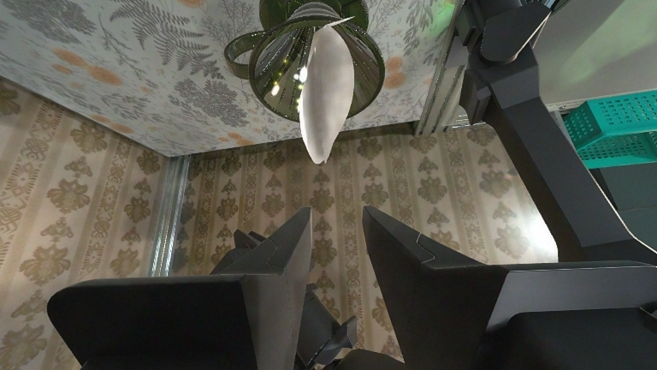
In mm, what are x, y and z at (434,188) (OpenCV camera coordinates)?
(263, 10, 557)

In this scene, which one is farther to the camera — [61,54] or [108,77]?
[108,77]

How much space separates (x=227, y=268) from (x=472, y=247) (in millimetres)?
580

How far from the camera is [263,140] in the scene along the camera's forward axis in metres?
0.588

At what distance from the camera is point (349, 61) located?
118mm

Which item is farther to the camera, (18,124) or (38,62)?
(18,124)

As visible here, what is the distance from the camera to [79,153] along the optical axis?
0.487m

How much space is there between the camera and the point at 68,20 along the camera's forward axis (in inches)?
11.30

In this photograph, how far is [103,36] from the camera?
30.9 centimetres

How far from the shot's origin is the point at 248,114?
48.4 centimetres

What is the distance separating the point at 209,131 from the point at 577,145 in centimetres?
86.8

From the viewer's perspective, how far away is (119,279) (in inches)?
1.29

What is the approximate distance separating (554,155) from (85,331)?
31.2cm

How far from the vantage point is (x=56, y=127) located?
45.6 cm

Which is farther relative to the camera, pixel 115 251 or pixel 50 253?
pixel 115 251

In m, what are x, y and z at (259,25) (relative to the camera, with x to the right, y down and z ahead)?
(-0.094, -0.217, 0.305)

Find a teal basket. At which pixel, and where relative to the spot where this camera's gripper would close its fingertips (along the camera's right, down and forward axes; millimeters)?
(633, 109), offset (630, -173, 357)

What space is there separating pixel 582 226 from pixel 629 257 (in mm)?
31
